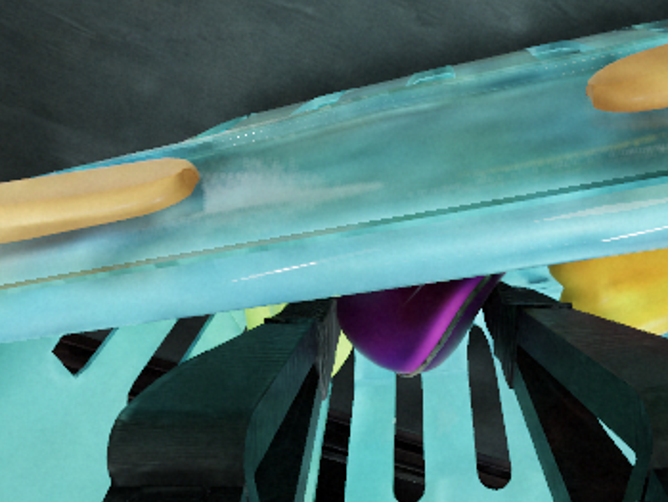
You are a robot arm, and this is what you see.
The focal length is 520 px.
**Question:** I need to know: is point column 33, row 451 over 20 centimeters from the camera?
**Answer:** no

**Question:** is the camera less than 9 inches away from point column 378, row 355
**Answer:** yes

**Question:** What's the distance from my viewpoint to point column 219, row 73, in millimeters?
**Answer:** Approximately 181 millimeters.

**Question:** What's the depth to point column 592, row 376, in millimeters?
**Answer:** Looks like 82 millimeters.

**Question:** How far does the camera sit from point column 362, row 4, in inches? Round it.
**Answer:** It's 6 inches away.

